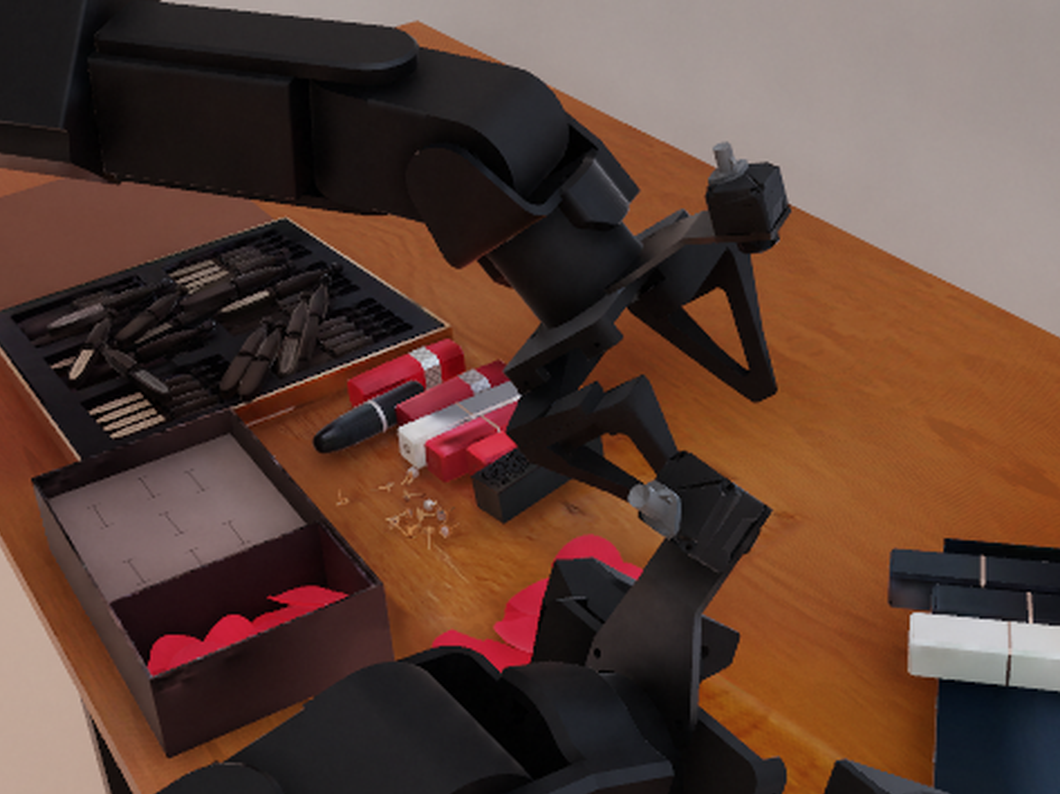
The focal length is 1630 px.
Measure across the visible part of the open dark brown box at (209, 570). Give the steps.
Actual span ≈ 12.8 cm
Edges: (92, 623), (326, 518)
Apparent span = sqrt((326 - 92)^2 + (623 - 518)^2) = 256 px
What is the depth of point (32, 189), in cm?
135.4
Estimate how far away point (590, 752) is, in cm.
46.7
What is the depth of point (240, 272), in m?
1.132
